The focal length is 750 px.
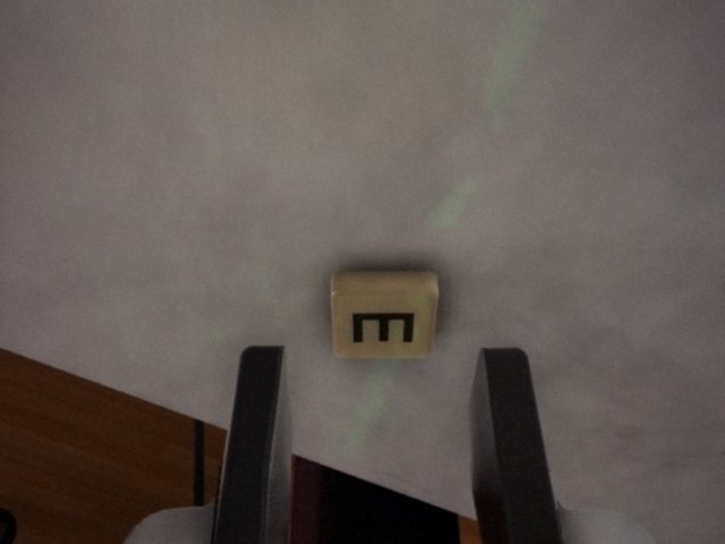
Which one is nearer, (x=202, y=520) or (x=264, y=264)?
(x=202, y=520)

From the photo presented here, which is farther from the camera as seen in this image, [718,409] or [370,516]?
[370,516]

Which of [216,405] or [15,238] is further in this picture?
[216,405]

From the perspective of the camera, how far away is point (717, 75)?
0.109 meters

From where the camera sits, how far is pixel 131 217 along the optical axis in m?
0.128

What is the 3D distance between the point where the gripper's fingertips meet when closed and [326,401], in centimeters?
4.2

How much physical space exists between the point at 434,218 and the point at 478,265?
14mm

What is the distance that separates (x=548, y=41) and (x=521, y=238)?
3.7 cm

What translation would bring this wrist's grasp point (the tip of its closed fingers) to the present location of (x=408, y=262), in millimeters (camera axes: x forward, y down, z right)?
(10, -19, 5)

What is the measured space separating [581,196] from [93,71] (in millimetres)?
79

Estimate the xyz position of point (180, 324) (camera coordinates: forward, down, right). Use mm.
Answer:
(147, 10, -36)

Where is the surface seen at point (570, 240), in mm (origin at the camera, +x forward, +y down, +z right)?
(132, -5, 36)

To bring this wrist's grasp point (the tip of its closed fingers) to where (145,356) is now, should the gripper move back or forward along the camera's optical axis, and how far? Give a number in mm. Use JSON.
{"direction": "forward", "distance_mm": 29}

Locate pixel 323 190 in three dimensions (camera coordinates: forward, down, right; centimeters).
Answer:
(12.4, -1.3, -0.6)

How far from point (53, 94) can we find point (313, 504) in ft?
1.328

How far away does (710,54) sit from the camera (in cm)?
10.7

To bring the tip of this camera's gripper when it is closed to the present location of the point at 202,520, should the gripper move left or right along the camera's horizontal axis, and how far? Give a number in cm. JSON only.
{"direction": "left", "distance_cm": 2.5}

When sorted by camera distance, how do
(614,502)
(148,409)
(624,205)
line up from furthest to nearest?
(148,409)
(614,502)
(624,205)

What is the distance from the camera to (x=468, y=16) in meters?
0.103

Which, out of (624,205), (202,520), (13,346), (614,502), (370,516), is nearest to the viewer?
(202,520)

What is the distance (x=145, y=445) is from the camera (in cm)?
128.5

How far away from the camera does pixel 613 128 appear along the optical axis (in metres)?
0.116

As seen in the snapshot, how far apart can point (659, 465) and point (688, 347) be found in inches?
1.75

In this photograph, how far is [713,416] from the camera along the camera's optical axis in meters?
0.168

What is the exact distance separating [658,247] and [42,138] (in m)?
0.105

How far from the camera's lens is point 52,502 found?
141.8 cm

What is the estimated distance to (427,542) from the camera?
47.9cm
